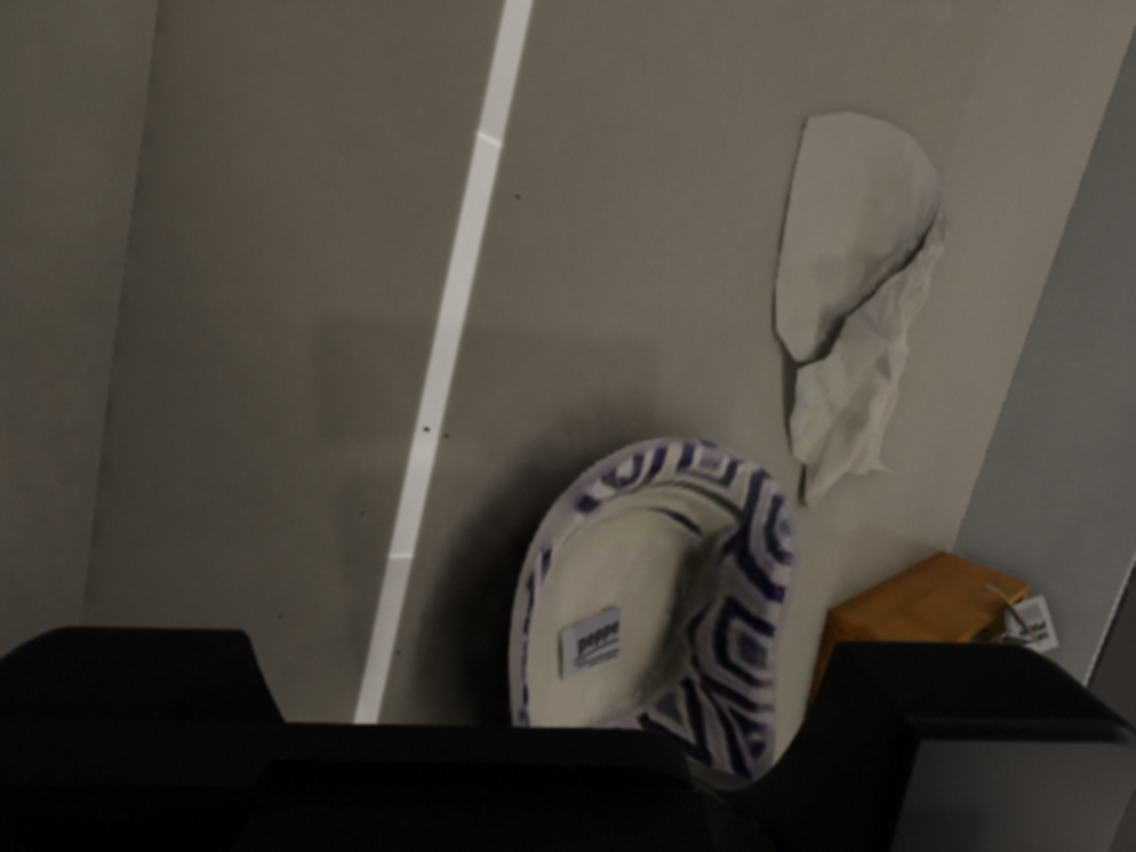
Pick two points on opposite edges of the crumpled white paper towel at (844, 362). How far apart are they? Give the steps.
Physical span ≈ 17.9 cm
Opposite edges: (823, 494), (885, 121)
Apparent span = √((885 − 823)² + (494 − 121)²) = 378 px
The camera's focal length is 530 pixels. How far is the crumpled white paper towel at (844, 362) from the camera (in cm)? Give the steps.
Distance = focal length × physical span / apparent span = 530 × 17.9 / 378 = 25.1 cm
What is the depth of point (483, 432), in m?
0.164
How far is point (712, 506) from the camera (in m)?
0.204
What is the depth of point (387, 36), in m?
0.123
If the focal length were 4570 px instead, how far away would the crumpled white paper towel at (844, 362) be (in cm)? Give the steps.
Distance = focal length × physical span / apparent span = 4570 × 17.9 / 378 = 216.4 cm
